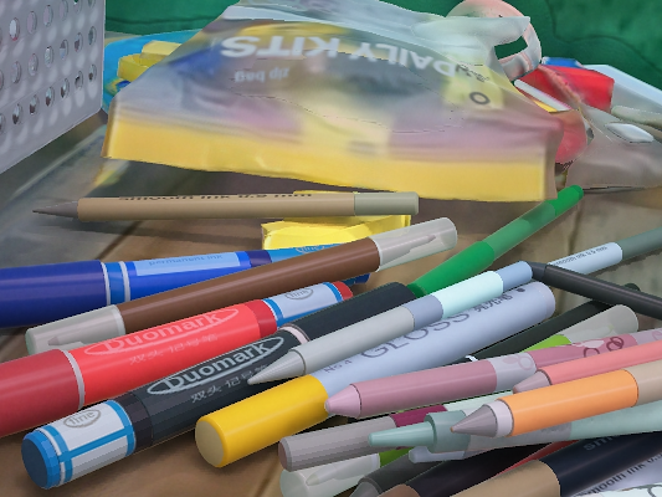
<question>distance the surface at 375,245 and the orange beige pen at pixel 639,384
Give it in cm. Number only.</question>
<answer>13.3</answer>
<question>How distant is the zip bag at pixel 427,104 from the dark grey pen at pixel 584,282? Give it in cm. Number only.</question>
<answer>12.3</answer>
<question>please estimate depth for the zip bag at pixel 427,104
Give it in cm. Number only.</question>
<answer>49.0</answer>
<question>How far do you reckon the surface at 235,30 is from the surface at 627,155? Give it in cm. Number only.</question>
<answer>18.8</answer>
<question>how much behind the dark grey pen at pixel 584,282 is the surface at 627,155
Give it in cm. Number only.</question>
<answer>13.5</answer>
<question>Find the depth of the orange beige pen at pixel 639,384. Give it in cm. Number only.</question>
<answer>29.0</answer>
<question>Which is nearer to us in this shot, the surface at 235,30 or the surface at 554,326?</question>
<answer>surface at 554,326</answer>
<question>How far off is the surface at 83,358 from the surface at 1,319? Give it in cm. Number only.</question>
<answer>5.2</answer>
